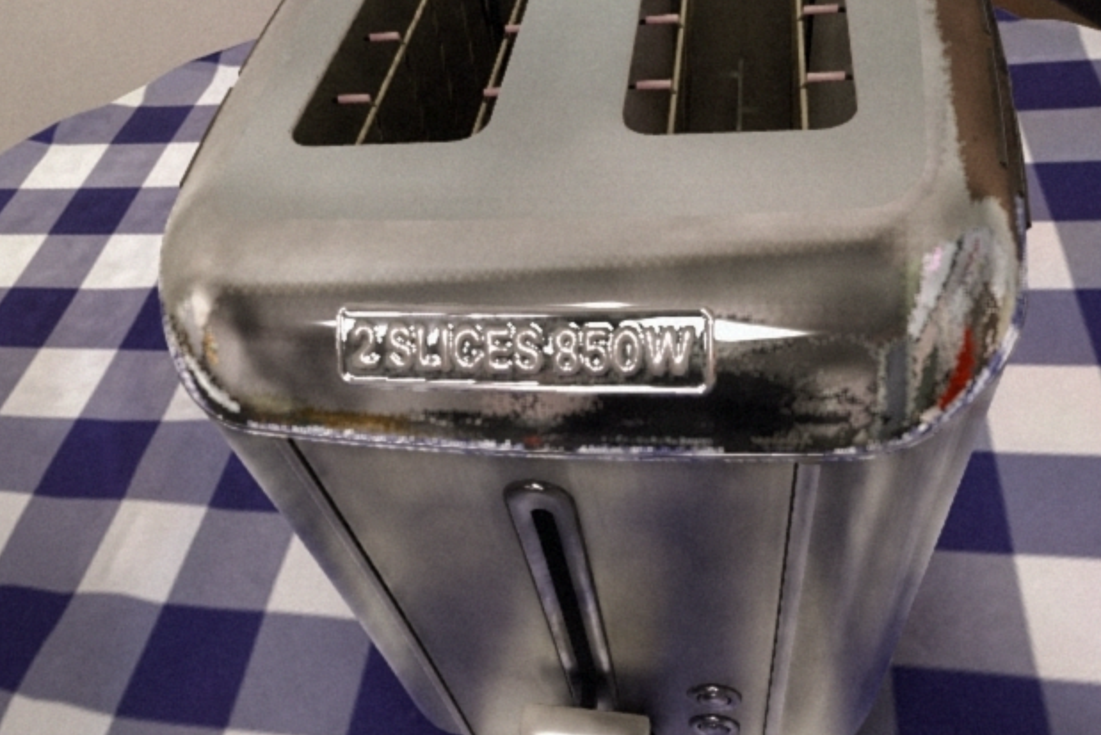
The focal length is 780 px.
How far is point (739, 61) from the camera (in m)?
0.268
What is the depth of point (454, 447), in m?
0.117
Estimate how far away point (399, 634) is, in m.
0.182
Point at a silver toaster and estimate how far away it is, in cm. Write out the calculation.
Pixel: (614, 285)
Edge pixels: (172, 356), (1025, 242)
Span in the image = sqrt((1025 - 172)^2 + (356 - 242)^2) = 861 px
Actual span ≈ 12.5 cm
Distance = focal length * actual span / span in the image = 780 * 12.5 / 861 = 11.3 cm
